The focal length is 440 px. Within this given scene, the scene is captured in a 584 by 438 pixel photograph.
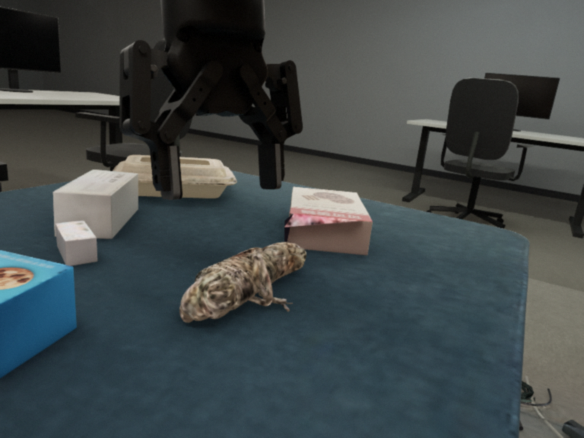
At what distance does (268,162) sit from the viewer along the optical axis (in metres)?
0.367

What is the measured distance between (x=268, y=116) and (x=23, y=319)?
222mm

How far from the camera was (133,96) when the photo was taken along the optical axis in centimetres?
28.3

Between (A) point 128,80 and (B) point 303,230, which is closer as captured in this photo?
(A) point 128,80

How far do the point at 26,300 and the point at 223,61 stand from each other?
0.211 meters

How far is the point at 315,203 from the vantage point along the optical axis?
0.599 meters

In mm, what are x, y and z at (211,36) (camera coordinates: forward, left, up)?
(313, 57, 129)

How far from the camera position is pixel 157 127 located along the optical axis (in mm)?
300

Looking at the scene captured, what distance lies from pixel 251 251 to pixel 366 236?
17.7 cm

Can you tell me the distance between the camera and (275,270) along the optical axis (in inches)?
16.80

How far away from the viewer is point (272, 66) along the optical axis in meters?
0.360

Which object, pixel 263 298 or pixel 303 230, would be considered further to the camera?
pixel 303 230

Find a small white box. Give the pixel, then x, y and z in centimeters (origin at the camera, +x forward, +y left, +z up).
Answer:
(74, 242), at (43.8, 21.6, -2.3)

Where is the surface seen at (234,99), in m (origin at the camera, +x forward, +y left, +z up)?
(0.332, 0.043, 0.090)

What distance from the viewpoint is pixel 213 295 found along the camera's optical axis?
0.353 m

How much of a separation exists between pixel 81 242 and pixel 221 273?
0.170 metres

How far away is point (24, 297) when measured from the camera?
285mm

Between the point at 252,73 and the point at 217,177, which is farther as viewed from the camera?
the point at 217,177
